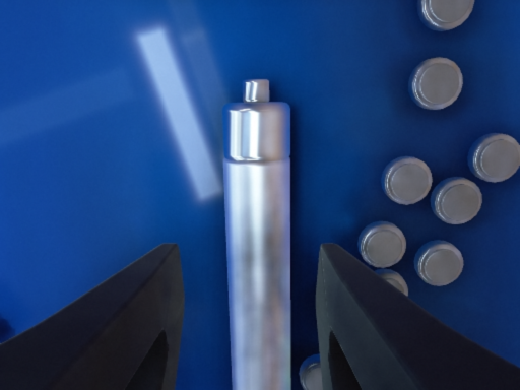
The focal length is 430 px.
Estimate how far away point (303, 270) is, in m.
0.093
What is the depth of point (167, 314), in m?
0.065
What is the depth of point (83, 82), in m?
0.084
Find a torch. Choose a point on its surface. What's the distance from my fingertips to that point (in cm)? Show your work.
Where the fingertips would meet: at (249, 272), depth ≈ 7.7 cm
Torch: at (265, 221), depth ≈ 7.7 cm
Forward = object depth - fingertip depth = 7.7 - 7.7 = 0.0 cm
Right of the fingertips ≈ 0.3 cm
Down from the fingertips ≈ -0.9 cm
Distance = √(forward² + right² + down²) = √(0.0² + 0.3² + (-0.9)²) = 0.9 cm
